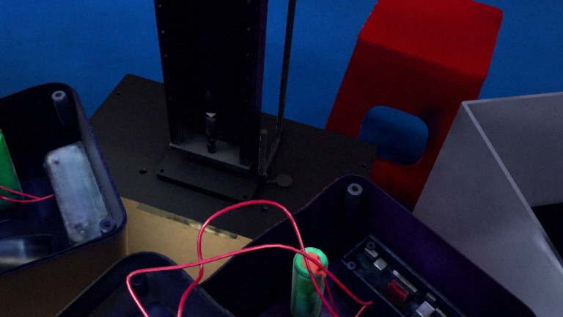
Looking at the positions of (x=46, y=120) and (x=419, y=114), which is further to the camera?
(x=419, y=114)

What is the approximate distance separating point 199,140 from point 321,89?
819 millimetres

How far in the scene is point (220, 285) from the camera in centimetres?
30.2

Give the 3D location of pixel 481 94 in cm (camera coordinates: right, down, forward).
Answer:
(63.0, -20.2, 168.6)

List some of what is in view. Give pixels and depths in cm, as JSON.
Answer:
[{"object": "grey rectangular slab", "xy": [63, 169], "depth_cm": 37.7}]

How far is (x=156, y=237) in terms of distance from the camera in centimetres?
40.3

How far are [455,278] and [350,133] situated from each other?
92.8 centimetres

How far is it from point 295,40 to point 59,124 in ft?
4.79

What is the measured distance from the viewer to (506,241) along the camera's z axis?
67.1cm

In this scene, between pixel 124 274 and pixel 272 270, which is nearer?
pixel 124 274

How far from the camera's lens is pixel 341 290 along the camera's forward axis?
1.211 feet

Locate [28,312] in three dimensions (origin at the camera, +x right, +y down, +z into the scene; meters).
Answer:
(-0.152, 0.093, 0.322)

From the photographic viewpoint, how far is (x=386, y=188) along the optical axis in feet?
4.26

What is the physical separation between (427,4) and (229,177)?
0.62 metres

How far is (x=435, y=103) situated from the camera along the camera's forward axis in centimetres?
110.3

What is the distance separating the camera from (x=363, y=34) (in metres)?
1.08

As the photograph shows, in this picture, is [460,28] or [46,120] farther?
[460,28]

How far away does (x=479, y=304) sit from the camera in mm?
317
